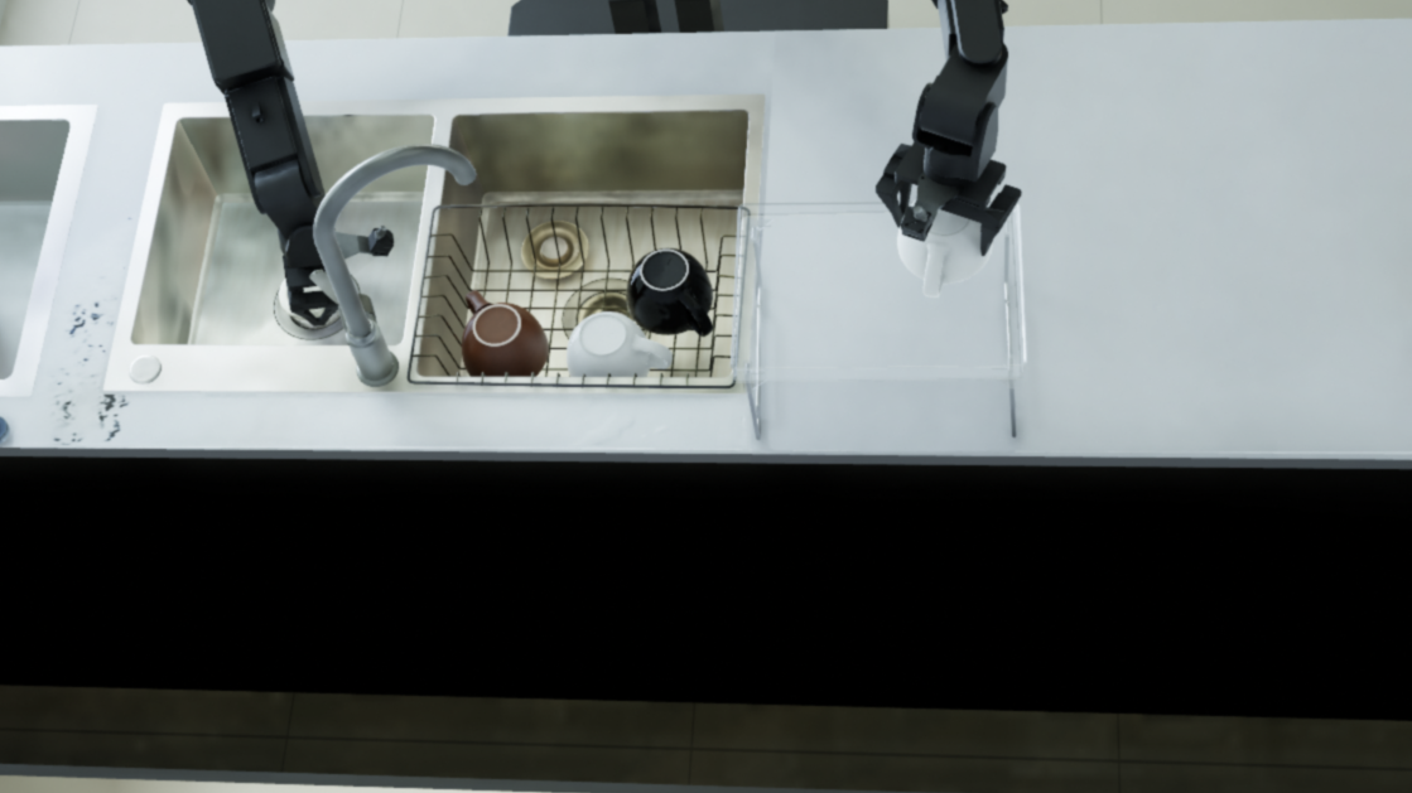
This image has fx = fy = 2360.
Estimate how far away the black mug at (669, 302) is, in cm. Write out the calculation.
Actual size ≈ 10.4 cm
Endpoints: (669, 248), (669, 335)
Apparent size = 335 − 248 = 87 px
Distance = focal length × actual size / apparent size = 2360 × 10.4 / 87 = 282.1 cm
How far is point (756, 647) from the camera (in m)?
3.148
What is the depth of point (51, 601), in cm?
321.1
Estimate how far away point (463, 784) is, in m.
3.450
